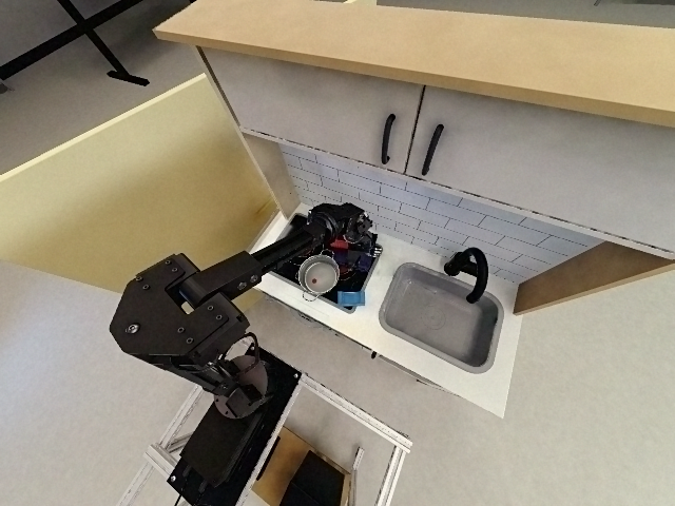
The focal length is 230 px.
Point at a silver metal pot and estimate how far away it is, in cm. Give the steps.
Location: (306, 272)
Opposite edges: (300, 285), (337, 265)
Apparent size = √((337 - 300)² + (285 - 265)²) = 42 px
Actual size ≈ 10.0 cm
Depth = focal length × actual size / apparent size = 230 × 10.0 / 42 = 54.8 cm
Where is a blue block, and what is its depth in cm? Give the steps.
Location: (360, 297)
Opposite edges: (337, 298), (364, 298)
Apparent size = 364 - 337 = 27 px
Actual size ≈ 6.1 cm
Depth = focal length × actual size / apparent size = 230 × 6.1 / 27 = 52.0 cm
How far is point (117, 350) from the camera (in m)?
1.231
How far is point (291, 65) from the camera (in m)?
0.258
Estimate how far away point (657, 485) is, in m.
0.823
